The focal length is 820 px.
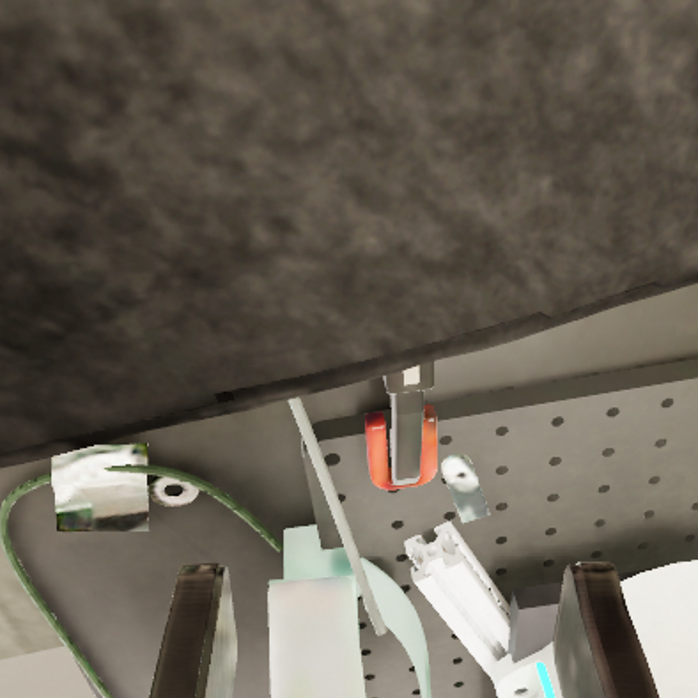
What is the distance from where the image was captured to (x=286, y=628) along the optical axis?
12.08 inches

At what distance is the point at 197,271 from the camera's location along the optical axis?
0.699 feet

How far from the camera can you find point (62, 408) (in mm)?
235

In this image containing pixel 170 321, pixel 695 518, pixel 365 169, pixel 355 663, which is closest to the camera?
pixel 365 169

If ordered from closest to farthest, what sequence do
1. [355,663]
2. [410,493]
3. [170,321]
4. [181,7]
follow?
[181,7], [170,321], [355,663], [410,493]

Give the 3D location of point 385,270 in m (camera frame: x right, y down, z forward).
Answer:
(0.010, -0.021, 0.219)

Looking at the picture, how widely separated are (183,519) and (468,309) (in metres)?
0.219

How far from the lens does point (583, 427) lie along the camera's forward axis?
1.209ft

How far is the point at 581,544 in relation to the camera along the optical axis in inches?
16.53

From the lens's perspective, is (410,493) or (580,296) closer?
(580,296)

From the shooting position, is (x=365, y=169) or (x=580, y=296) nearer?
(x=365, y=169)

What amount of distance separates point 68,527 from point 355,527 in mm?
132

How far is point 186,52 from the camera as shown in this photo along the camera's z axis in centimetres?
18.0

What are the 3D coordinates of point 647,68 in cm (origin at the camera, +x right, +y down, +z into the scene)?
(7.1, -6.7, 19.3)

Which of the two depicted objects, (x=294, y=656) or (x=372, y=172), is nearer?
(x=372, y=172)

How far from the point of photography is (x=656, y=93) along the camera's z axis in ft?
0.646

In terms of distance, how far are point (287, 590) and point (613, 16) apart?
0.761ft

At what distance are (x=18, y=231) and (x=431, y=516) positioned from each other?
250 millimetres

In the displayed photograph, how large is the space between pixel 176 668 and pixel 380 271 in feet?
0.430

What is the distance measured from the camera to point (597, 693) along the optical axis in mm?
108

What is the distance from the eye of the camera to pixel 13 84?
0.591ft

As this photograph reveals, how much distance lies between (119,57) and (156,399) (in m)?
0.097

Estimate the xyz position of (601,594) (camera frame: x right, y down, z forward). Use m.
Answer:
(0.036, 0.035, 0.118)
